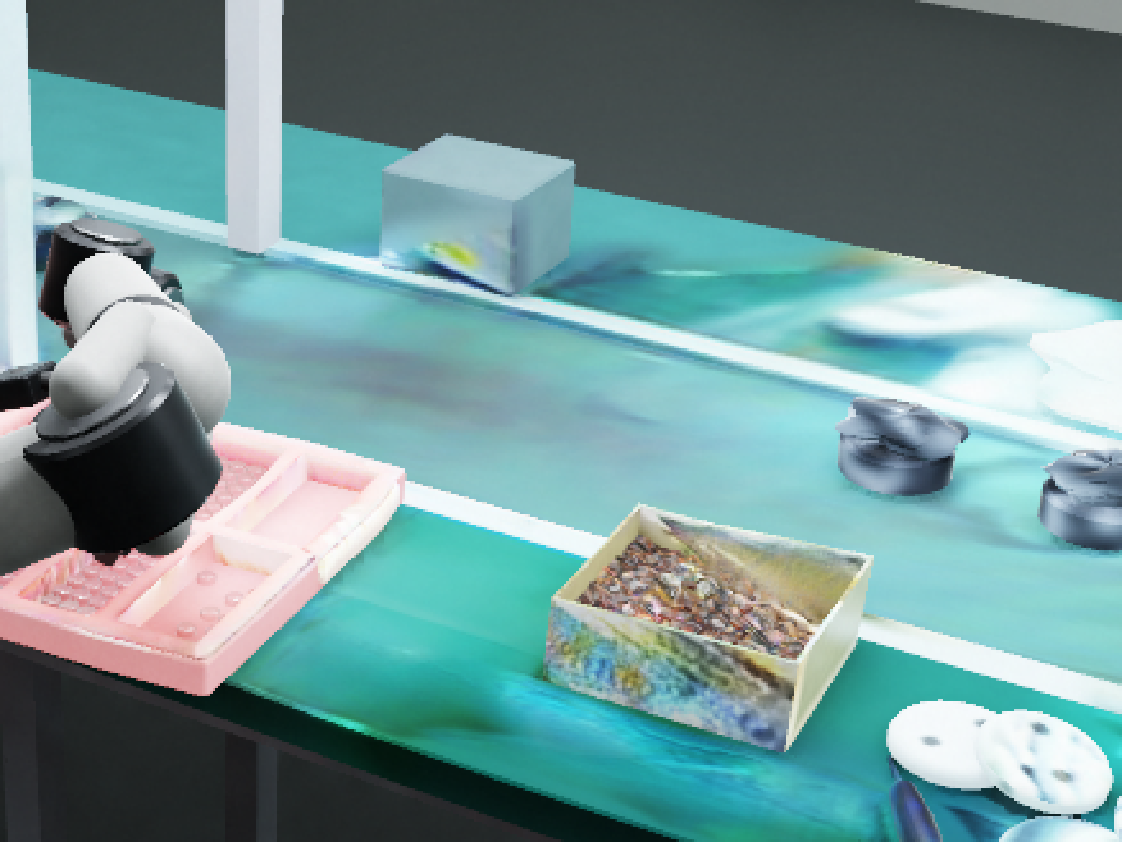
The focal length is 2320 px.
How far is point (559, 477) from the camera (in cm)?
185.5
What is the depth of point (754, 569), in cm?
163.1
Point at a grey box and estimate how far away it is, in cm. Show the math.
Location: (480, 236)
Endpoints: (382, 195), (570, 235)
Apparent size = √((570 − 382)² + (235 − 195)²) = 192 px
Physical size ≈ 19.0 cm
Depth = focal length × physical size ÷ apparent size = 2320 × 19.0 ÷ 192 = 229.6 cm
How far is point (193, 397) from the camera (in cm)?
121.7
